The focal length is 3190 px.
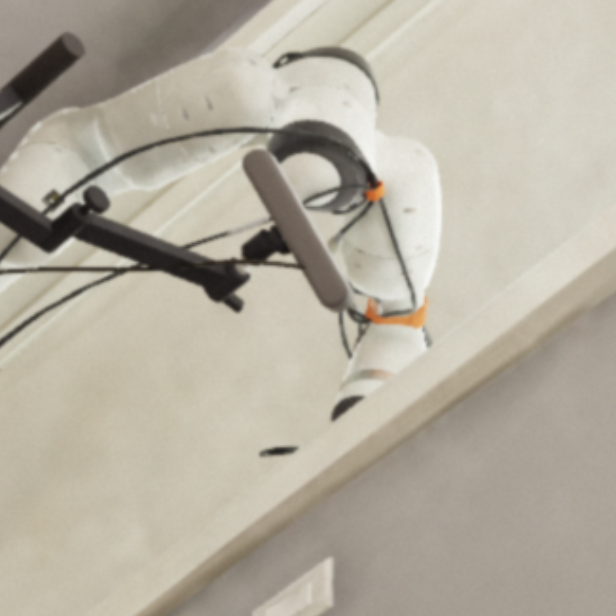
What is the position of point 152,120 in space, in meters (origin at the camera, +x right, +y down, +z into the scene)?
(-0.167, -0.202, 3.434)

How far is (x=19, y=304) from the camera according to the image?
445.4 centimetres

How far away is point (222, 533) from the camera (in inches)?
138.14

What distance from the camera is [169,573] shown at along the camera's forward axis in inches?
139.93

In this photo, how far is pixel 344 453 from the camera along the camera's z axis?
3.398 m

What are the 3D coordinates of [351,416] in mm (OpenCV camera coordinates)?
(47, 116, 3427)

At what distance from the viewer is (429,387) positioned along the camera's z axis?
333.3 cm

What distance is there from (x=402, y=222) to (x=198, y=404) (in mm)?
817

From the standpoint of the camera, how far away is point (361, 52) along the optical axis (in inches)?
162.66

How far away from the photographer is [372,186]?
134.17 inches

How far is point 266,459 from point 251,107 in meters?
0.798

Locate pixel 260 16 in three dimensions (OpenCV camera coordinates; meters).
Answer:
(-0.062, -0.382, 4.171)

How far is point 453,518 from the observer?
3.233 m

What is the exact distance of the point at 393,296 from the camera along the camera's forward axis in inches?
138.90
